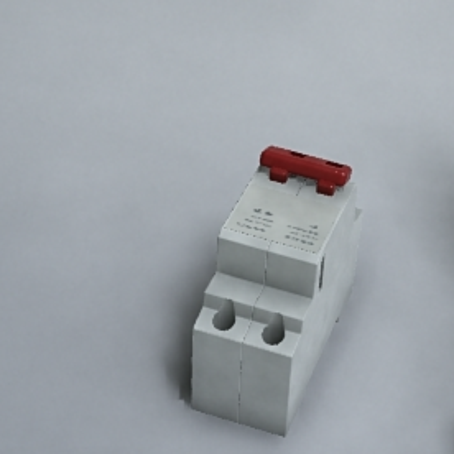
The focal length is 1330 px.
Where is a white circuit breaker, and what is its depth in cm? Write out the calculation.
Location: (249, 364)
Opposite edges: (241, 424), (314, 156)
Apparent size = sqrt((314 - 241)**2 + (424 - 156)**2) = 278 px
True size ~ 9.2 cm
Depth = focal length * true size / apparent size = 1330 * 9.2 / 278 = 44.0 cm
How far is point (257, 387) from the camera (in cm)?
42.8
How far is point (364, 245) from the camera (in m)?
0.518
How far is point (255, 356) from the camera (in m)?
0.420
